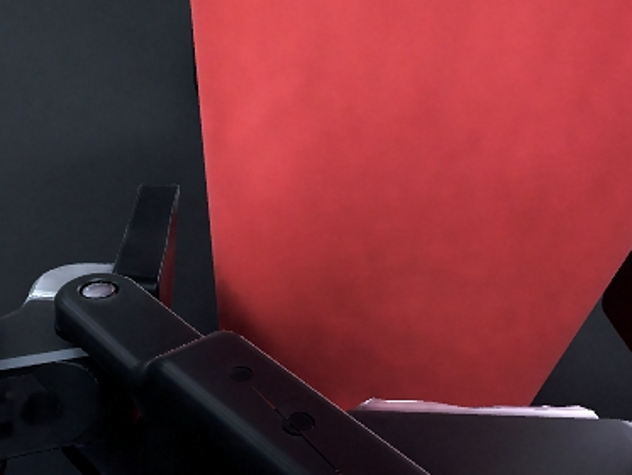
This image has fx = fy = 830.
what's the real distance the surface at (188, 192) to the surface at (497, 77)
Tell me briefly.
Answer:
6.1 inches or so.
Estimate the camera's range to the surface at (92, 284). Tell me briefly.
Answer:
Maybe 4.7 inches.
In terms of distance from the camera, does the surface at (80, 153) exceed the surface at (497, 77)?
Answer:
Yes.
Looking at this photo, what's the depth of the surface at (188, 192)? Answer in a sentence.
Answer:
Its depth is about 9.0 inches.
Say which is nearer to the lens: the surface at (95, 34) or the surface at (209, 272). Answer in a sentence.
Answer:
That's the surface at (209, 272).
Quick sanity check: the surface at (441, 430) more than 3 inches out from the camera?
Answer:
Yes.
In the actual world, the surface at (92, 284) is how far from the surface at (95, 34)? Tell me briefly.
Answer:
7.4 inches
